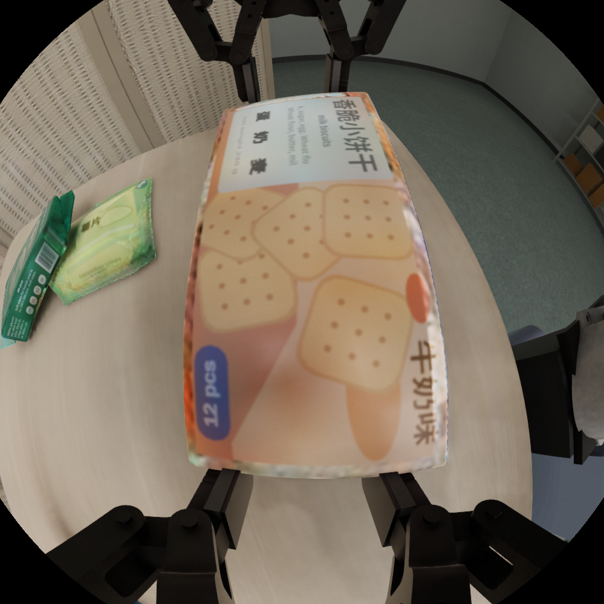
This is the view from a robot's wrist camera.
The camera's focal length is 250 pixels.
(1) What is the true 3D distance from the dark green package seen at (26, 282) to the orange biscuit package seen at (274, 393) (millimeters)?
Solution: 280 mm
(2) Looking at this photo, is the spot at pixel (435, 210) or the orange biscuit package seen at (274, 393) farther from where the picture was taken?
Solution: the spot at pixel (435, 210)
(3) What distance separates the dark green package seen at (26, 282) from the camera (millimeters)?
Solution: 137 mm
